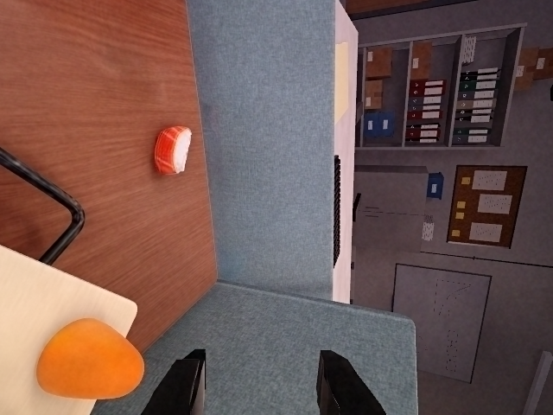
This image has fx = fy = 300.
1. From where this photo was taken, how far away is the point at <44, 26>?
219mm
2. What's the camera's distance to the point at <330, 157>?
488mm
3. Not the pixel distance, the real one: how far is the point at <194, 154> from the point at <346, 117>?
826mm
